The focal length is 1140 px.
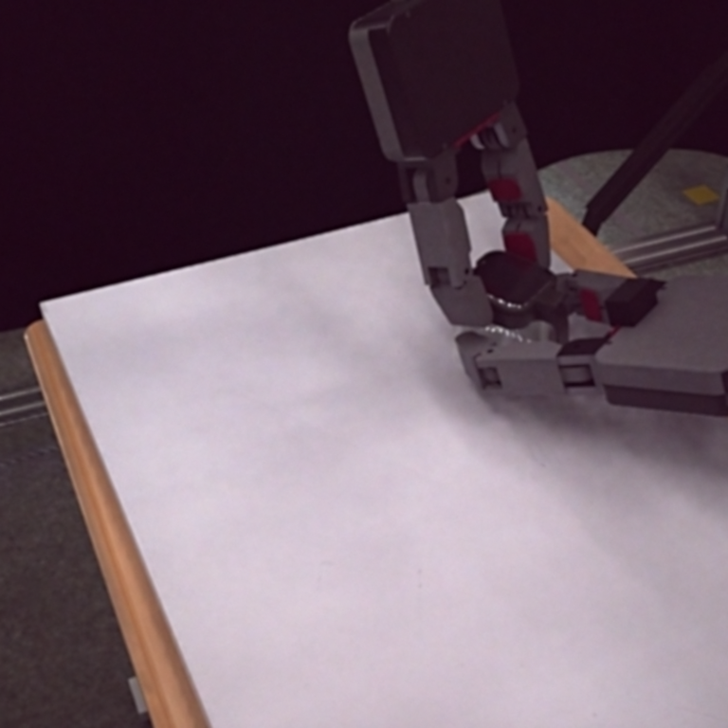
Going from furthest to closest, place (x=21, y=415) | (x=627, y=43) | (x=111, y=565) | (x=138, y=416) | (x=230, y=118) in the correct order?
(x=627, y=43), (x=230, y=118), (x=21, y=415), (x=138, y=416), (x=111, y=565)

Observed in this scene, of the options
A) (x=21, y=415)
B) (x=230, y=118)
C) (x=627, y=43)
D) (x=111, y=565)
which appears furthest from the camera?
(x=627, y=43)

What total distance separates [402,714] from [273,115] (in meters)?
1.560

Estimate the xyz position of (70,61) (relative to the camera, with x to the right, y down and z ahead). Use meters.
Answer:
(-0.495, -0.511, 1.927)

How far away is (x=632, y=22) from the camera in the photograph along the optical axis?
2.449 m

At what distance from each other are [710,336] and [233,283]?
49.2 cm

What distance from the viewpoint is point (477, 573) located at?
2.810ft

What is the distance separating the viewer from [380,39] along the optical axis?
2.765 ft

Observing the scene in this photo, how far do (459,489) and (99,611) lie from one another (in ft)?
2.886

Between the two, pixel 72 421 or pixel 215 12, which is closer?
pixel 72 421

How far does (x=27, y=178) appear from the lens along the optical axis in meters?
2.001

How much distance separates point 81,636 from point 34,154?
0.858 m

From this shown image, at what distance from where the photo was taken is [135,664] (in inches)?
32.35

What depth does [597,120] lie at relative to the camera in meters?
2.557

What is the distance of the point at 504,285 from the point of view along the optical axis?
0.983 m

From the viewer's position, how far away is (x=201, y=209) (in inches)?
85.33

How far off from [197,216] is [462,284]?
132.0 cm

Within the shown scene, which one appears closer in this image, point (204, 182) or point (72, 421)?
point (72, 421)

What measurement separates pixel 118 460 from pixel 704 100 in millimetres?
1503

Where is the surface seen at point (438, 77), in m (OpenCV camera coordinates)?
(0.058, -0.222, 0.883)

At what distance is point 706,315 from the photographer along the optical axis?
878 millimetres

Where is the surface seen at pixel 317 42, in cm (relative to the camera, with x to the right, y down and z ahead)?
(-8.7, -60.0, 212.6)

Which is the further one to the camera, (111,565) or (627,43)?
(627,43)
